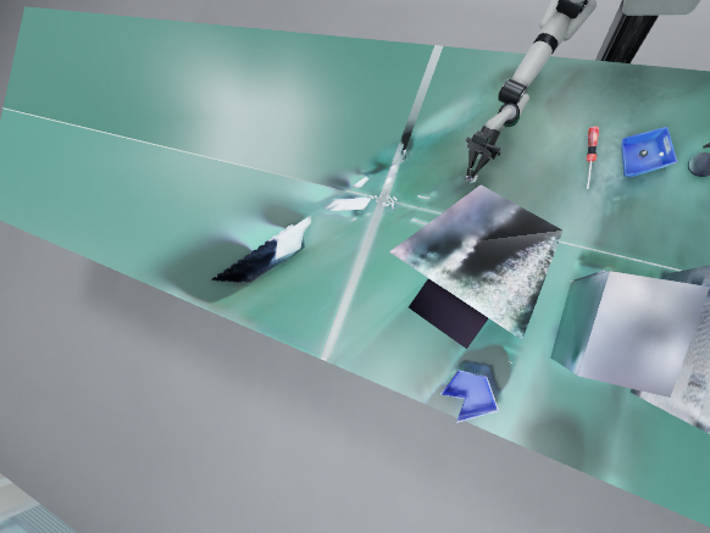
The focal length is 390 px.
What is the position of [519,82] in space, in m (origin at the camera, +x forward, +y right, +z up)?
(1.087, 0.466, 0.523)

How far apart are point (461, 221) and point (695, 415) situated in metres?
0.610

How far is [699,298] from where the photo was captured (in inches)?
30.96

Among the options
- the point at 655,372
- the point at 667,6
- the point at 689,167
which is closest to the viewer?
the point at 655,372

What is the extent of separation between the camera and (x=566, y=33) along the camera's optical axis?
107.1 cm

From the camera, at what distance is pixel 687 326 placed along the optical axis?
787mm

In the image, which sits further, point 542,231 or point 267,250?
point 267,250

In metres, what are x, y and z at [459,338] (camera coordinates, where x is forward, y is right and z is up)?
(0.912, 0.248, -0.170)

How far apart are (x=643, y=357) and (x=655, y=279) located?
6.54 inches

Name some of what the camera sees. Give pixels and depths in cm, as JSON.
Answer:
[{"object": "black box", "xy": [441, 312], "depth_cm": 93.2}, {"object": "mottled square panel", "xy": [470, 239], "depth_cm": 92.0}, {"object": "grey box", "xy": [594, 325], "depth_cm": 83.7}, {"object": "blue parts bin", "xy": [637, 143], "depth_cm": 115.6}]

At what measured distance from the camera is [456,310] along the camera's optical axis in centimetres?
92.1

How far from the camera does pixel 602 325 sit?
0.833 meters

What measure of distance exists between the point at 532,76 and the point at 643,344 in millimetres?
760

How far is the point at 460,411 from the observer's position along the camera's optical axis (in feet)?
3.940

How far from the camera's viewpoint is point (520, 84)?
1.078m

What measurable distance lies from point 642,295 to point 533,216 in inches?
10.81

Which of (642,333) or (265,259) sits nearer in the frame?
(642,333)

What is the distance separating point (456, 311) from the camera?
92.1 centimetres
